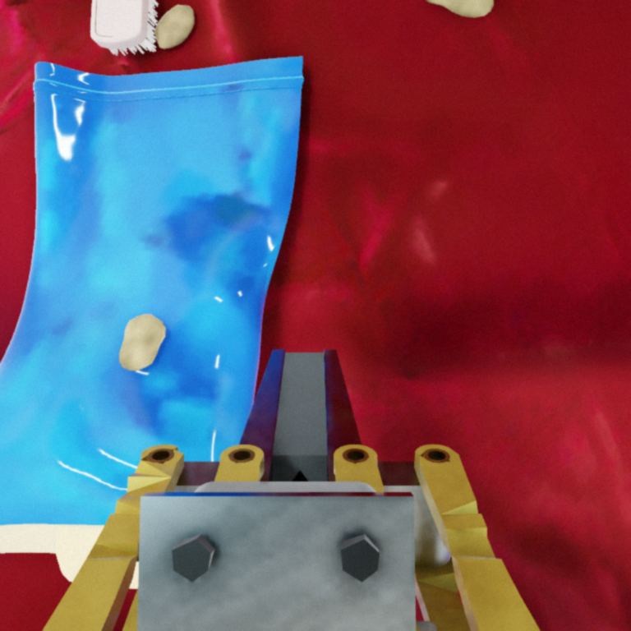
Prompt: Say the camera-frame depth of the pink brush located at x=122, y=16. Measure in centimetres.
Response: 35.5cm

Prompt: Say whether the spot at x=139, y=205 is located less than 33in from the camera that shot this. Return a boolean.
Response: True

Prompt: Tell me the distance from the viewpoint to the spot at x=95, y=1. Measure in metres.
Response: 0.360m

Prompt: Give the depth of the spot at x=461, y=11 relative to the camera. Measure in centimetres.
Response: 32.4cm

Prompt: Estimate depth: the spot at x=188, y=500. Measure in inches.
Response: 2.4in

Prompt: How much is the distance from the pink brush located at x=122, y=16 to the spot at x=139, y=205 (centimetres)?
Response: 11.8cm

